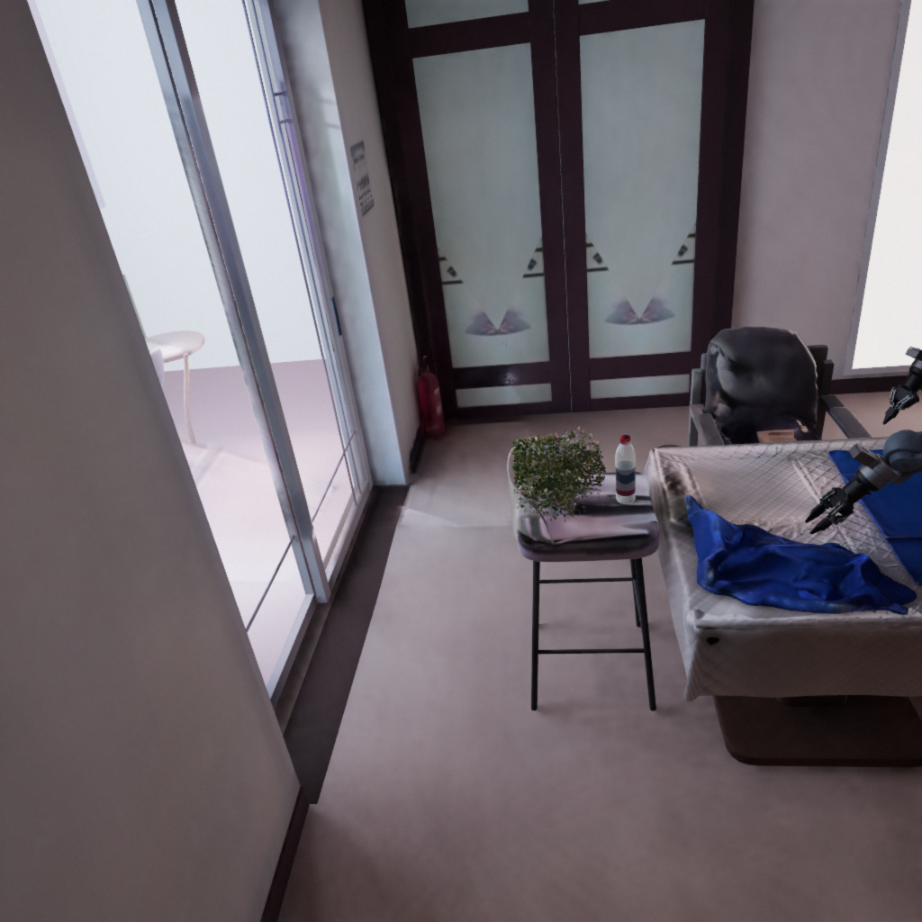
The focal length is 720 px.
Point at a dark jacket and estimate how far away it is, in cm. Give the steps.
Pixel: (769, 384)
Endpoints: (705, 377), (817, 377)
Span in pixels = 817 - 705 = 112 px
True span ≈ 42.5 cm
Distance = focal length * true span / span in pixels = 720 * 42.5 / 112 = 273.2 cm
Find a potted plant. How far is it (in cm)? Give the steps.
Pixel: (558, 500)
Endpoints: (515, 479), (604, 470)
Span in pixels = sqrt((604 - 515)^2 + (479 - 470)^2) = 89 px
True span ≈ 27.4 cm
Distance = focal length * true span / span in pixels = 720 * 27.4 / 89 = 221.7 cm
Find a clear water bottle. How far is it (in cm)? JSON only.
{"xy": [628, 473], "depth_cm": 224.4}
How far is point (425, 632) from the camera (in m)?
2.94
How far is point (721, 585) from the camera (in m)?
1.90
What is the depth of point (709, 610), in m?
1.85
